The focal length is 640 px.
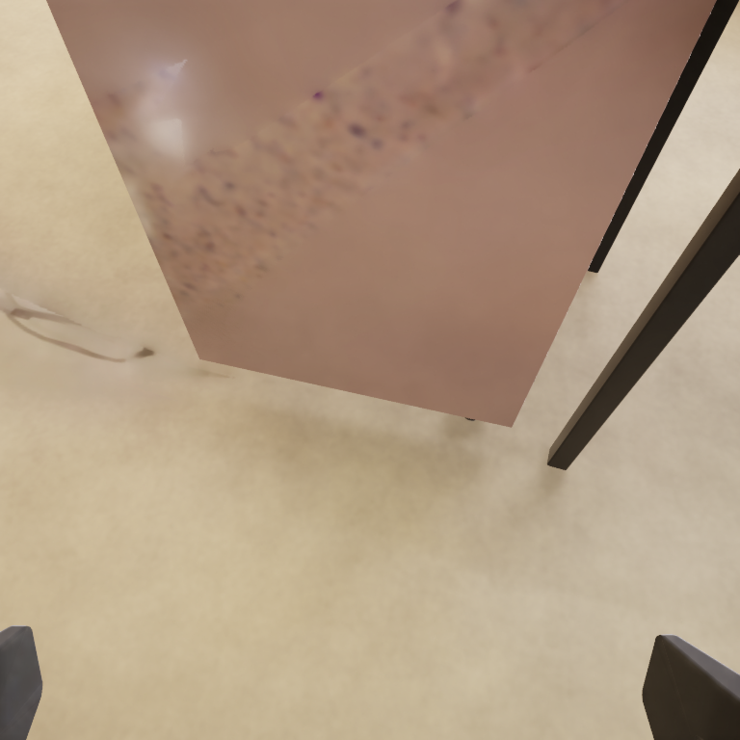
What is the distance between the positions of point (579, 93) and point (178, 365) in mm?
756

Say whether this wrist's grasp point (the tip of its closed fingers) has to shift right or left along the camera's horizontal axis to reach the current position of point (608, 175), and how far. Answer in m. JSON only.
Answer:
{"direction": "right", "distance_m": 0.197}

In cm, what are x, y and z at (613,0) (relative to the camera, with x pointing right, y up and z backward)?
(15.4, 23.4, -40.4)

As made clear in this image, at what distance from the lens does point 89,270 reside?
3.677 feet

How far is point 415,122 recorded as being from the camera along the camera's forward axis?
0.518 m

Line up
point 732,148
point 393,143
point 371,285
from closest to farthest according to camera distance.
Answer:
point 393,143, point 371,285, point 732,148

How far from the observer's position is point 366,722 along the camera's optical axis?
78.9 cm

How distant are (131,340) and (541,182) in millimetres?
752

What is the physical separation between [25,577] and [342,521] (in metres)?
0.438

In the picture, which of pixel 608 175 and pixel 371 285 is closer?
pixel 608 175

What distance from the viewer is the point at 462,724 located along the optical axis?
78.9 cm

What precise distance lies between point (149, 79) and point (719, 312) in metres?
0.961

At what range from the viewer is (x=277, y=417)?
3.236 feet

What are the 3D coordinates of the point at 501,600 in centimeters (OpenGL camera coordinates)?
(17.7, -31.1, -85.9)

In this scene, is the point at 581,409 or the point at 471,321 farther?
the point at 581,409

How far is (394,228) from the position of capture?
62.9cm

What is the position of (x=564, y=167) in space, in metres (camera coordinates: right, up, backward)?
(0.158, 0.165, -0.520)

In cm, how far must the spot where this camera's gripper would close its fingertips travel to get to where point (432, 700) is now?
79.3

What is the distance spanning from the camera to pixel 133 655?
82.4cm

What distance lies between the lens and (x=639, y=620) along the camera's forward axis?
847 mm

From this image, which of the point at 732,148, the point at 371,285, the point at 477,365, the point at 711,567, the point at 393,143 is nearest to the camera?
the point at 393,143

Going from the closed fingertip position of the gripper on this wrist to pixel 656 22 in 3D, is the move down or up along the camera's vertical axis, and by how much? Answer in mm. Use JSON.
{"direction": "up", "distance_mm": 270}

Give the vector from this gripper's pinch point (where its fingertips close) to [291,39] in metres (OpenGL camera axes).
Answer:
(-0.056, 0.296, -0.378)

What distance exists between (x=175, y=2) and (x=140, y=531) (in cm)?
68.2

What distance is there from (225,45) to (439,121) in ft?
0.584

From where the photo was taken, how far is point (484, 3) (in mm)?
425
